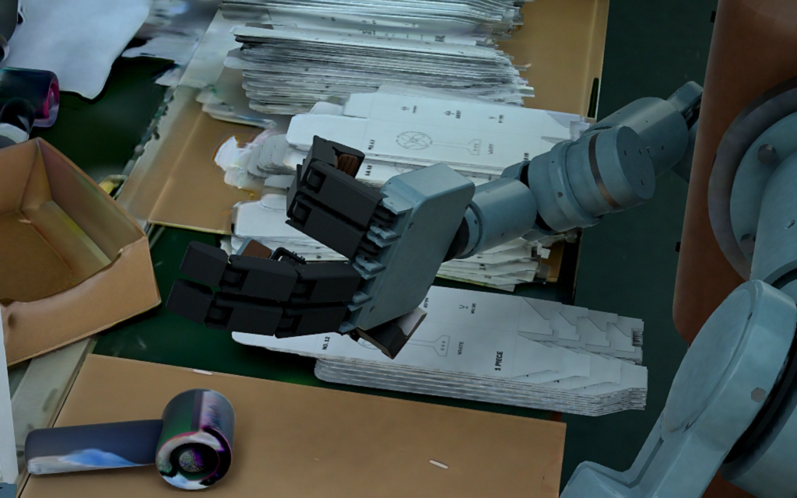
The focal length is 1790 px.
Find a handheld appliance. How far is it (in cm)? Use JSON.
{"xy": [200, 447], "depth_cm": 135.8}
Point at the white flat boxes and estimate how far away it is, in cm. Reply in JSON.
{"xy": [610, 373], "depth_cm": 149.0}
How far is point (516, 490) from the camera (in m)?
1.398
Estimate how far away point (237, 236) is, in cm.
164.4
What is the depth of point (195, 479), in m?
1.372
